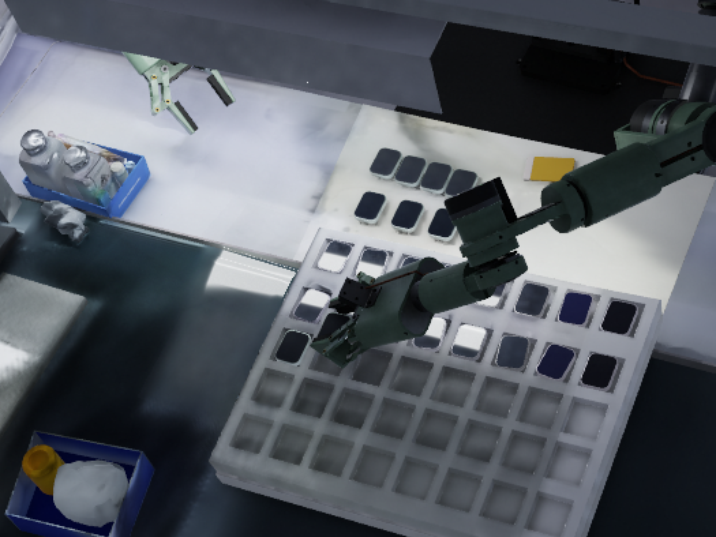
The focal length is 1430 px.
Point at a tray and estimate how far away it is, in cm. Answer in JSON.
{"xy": [362, 432], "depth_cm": 175.6}
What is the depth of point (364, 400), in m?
1.790
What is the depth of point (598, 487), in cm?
166.8
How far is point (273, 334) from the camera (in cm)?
185.9
